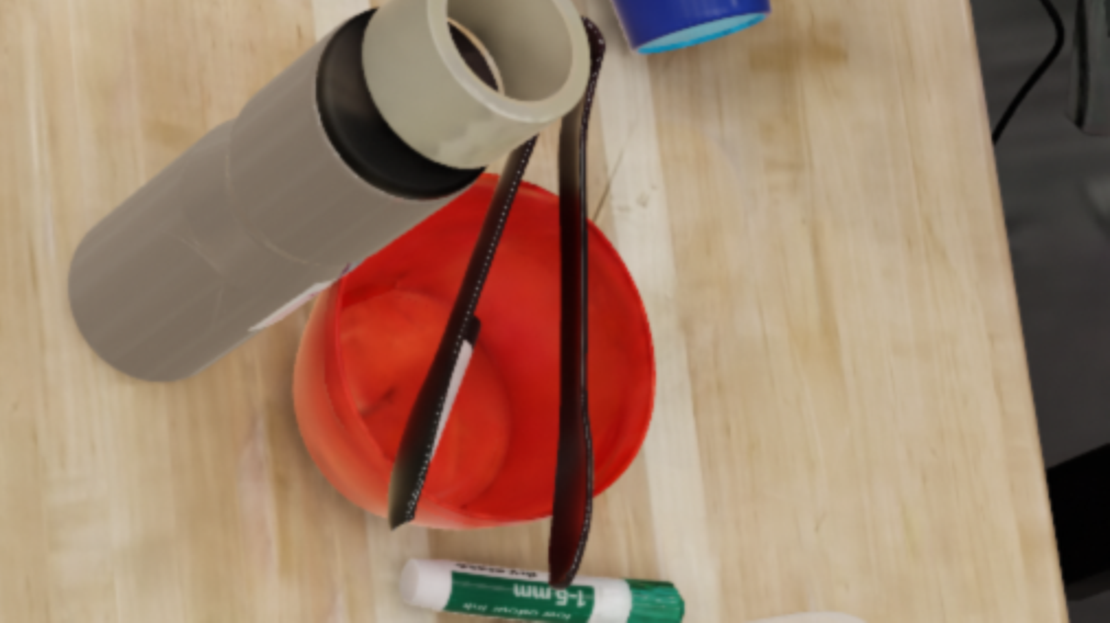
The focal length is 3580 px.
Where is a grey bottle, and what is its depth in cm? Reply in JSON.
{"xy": [213, 244], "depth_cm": 126.3}
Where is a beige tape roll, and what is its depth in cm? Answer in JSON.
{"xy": [398, 80], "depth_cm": 116.4}
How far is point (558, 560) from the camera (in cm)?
132.3
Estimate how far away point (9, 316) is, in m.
1.356
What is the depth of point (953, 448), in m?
1.543
